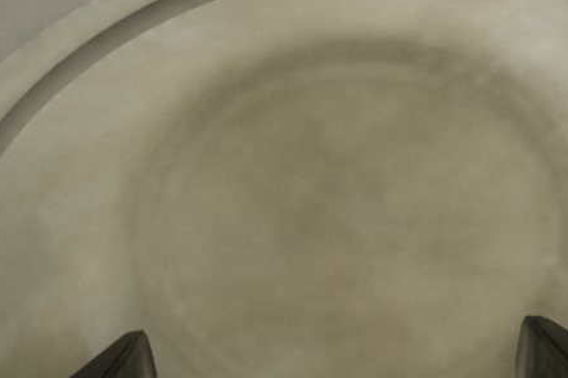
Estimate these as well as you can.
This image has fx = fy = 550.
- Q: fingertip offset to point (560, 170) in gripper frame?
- right 4.7 centimetres, up 2.1 centimetres, forward 3.0 centimetres
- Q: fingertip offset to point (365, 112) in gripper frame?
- right 0.8 centimetres, up 3.2 centimetres, forward 3.2 centimetres
